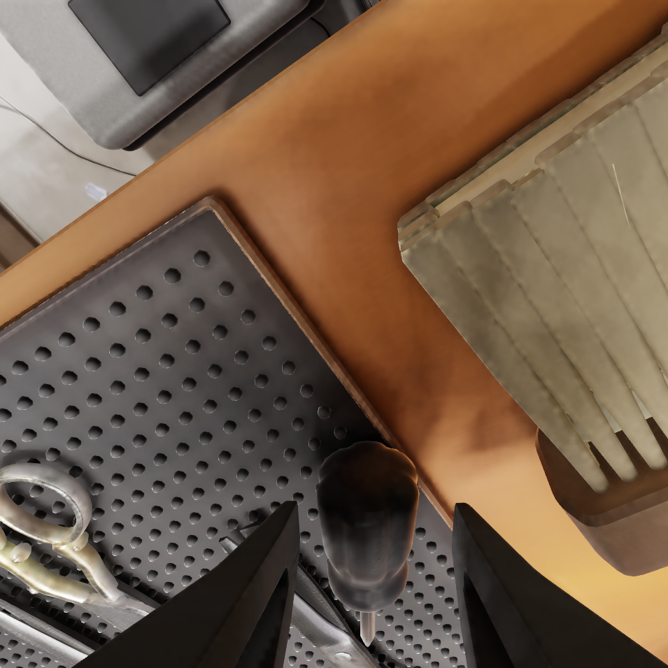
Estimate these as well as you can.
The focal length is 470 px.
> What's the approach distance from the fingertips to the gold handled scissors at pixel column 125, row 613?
It's 0.8 inches.
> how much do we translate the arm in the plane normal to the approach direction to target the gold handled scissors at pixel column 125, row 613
3.3 inches left and 2.3 inches down to line up with the gold handled scissors at pixel column 125, row 613.
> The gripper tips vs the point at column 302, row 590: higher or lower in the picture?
In the picture, the gripper tips appear higher than the point at column 302, row 590.
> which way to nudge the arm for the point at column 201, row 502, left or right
Left.
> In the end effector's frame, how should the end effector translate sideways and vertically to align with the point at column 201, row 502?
In the gripper's frame, pointing the fingers straight at the point at column 201, row 502 calls for a shift of 2.0 inches left and 0.5 inches down.
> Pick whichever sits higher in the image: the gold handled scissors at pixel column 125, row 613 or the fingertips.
The fingertips are higher in the image.
